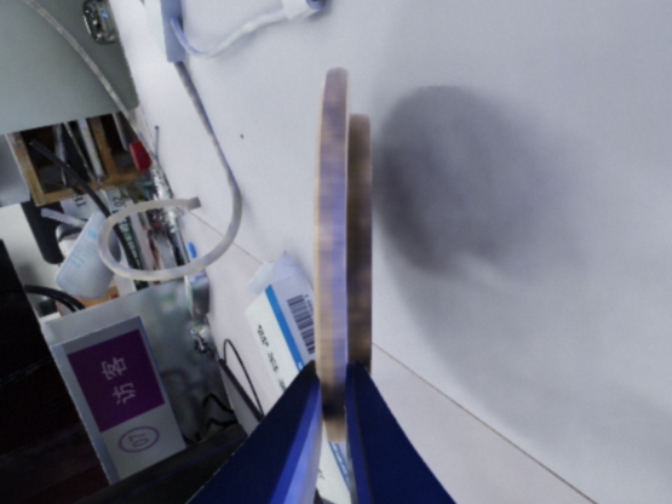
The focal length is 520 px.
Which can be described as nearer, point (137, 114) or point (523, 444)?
point (523, 444)

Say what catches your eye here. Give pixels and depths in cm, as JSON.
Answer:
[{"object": "cable", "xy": [155, 204], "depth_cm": 43.8}, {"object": "wooden mug lid", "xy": [338, 245], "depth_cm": 10.1}, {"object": "white adapter", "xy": [162, 30], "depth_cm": 33.6}]

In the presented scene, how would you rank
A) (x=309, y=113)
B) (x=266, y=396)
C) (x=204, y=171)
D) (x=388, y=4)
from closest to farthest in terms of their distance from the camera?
1. (x=388, y=4)
2. (x=309, y=113)
3. (x=204, y=171)
4. (x=266, y=396)

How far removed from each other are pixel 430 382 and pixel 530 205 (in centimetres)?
10.1

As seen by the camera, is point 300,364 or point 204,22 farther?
point 204,22

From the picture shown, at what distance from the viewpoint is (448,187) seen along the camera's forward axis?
6.21 inches

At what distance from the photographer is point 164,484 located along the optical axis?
59.5cm

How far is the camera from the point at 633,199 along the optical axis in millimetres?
105

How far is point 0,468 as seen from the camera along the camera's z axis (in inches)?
25.76

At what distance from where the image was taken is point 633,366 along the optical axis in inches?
4.67

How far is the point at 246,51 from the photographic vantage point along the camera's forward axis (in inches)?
10.36

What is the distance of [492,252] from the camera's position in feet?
0.491

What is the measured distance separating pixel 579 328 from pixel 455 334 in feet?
0.181

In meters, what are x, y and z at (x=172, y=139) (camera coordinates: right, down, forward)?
(-0.148, -0.102, 0.486)

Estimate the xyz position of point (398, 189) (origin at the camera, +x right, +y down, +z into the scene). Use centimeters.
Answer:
(2.2, -2.2, 18.2)

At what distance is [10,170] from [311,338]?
0.554m

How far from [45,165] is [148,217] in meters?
0.250

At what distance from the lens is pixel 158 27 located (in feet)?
1.127
